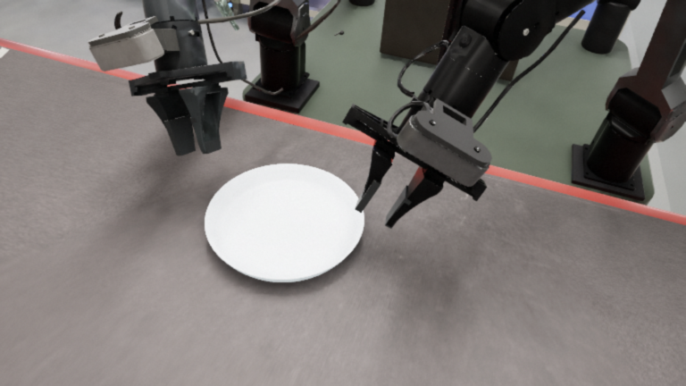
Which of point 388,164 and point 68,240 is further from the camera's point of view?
point 68,240

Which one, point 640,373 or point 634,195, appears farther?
point 634,195

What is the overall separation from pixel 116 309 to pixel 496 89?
0.81 m

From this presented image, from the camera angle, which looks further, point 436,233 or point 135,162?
point 135,162

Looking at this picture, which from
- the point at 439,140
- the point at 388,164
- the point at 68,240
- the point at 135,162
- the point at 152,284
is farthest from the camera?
the point at 135,162

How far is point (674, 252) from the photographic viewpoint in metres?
0.61

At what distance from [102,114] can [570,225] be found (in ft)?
2.31

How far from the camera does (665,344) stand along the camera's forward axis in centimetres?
51.2

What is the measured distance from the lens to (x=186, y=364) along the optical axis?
465mm

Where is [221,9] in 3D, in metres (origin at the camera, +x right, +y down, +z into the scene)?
(-0.136, -0.205, 0.537)

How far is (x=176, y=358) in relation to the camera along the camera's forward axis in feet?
1.54

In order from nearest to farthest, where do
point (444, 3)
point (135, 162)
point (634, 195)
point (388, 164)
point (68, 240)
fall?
point (388, 164)
point (68, 240)
point (135, 162)
point (634, 195)
point (444, 3)

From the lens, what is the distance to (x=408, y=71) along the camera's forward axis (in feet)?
3.37

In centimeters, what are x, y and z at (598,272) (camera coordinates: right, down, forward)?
(30.7, 9.6, 57.7)

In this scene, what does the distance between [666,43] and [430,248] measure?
40.9 centimetres

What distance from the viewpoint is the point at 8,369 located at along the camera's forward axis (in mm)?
451

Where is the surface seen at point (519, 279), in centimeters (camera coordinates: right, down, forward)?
(20.7, 10.1, 56.3)

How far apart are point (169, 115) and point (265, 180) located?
6.10 inches

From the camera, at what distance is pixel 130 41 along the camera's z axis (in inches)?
17.34

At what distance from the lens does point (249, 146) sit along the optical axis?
713 mm

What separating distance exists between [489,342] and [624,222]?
28.9cm

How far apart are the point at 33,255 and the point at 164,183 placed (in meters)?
0.17

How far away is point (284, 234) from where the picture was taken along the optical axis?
587 millimetres
